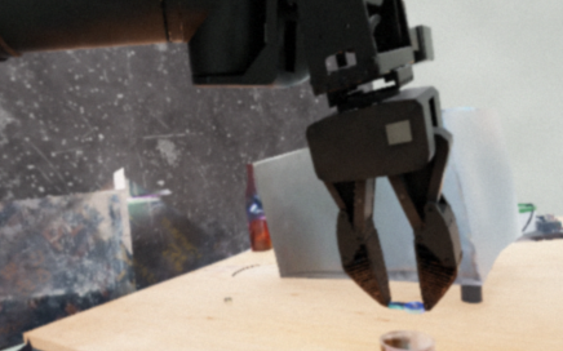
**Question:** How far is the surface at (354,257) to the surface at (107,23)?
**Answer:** 0.26 metres

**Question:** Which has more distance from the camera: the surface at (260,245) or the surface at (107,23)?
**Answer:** The surface at (260,245)

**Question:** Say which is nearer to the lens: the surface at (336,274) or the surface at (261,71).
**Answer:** The surface at (261,71)

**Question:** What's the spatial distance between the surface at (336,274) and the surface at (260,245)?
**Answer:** 0.41 metres

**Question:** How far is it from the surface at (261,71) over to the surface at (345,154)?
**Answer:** 0.08 metres

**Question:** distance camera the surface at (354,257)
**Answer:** 0.31 metres

